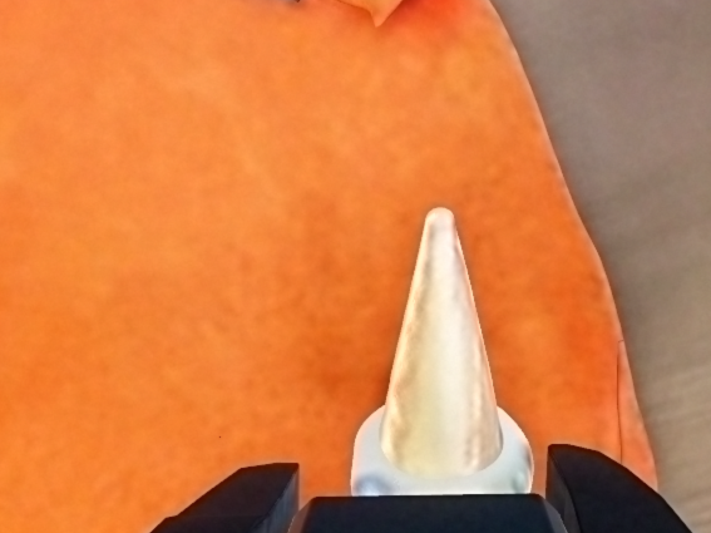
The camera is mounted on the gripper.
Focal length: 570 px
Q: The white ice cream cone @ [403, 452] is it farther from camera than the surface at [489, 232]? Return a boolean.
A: False
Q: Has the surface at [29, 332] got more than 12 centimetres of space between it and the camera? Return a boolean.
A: True
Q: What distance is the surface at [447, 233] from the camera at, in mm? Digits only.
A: 111
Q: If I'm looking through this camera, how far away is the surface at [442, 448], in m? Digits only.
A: 0.120
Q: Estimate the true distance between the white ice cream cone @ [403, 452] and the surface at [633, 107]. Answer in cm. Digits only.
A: 10.4
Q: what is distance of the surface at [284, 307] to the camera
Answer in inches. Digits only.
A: 6.2
